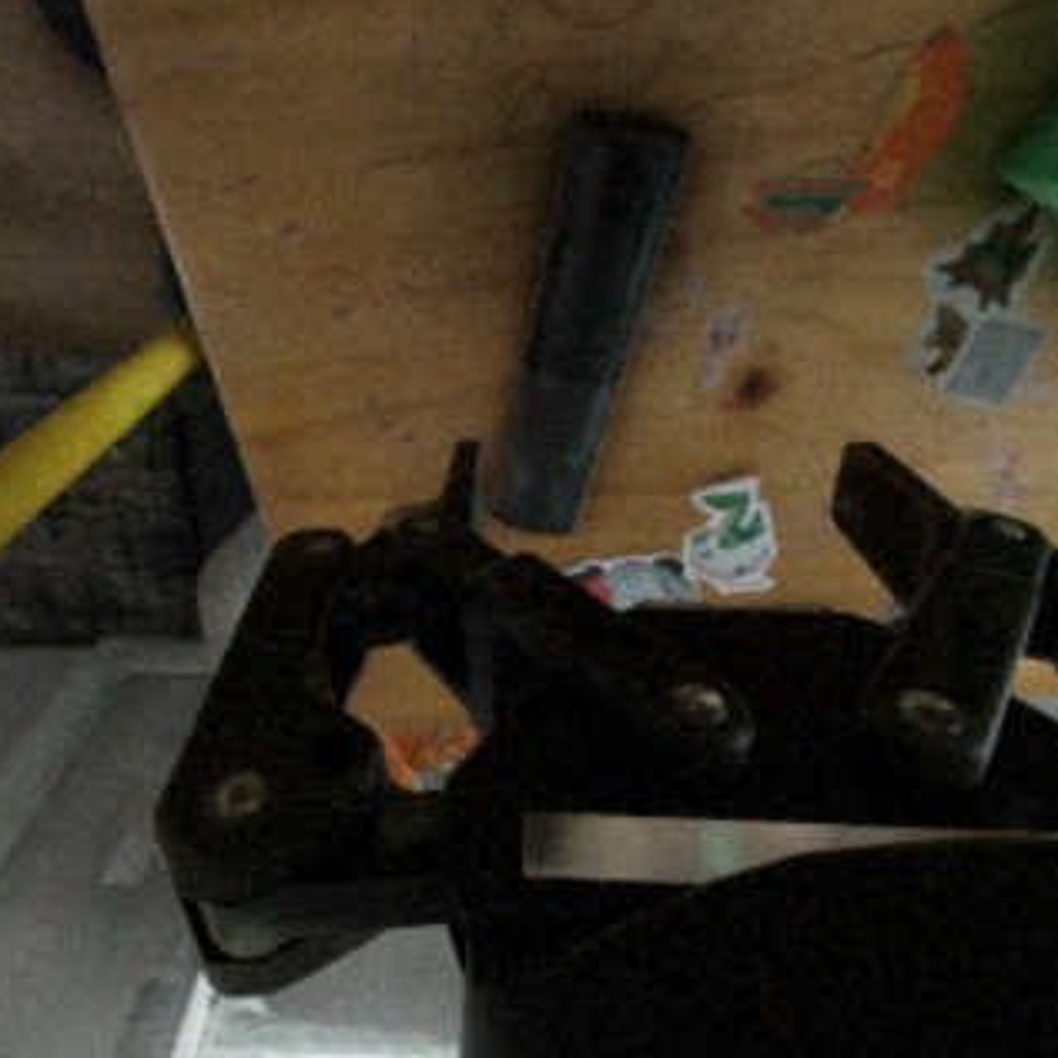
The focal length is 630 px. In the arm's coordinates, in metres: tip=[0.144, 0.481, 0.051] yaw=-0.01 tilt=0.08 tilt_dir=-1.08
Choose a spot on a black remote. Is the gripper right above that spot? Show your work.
Black remote: at (631, 162)
Going straight down, the gripper lands at: (614, 365)
Gap right in the picture ~ -0.001 m
Gap up in the picture ~ 0.066 m
Picture right, in the arm's axes = (cos(yaw), sin(yaw)) = (cos(-0.01), sin(-0.01)) = (1.000, -0.010)
Picture up, in the arm's axes = (-sin(yaw), cos(yaw)) = (0.010, 1.000)
Move = gap right * picture right + gap up * picture up = -0.001 * (1.000, -0.010) + 0.066 * (0.010, 1.000) = (0.000, 0.066) m
Goal = tip + move = (0.144, 0.481) + (0.000, 0.066) = (0.144, 0.547) m
Distance to move = sqrt(0.000**2 + 0.066**2) = 0.066 m
Lined up (within 0.02 m)? 0.066 >= 0.02, so no
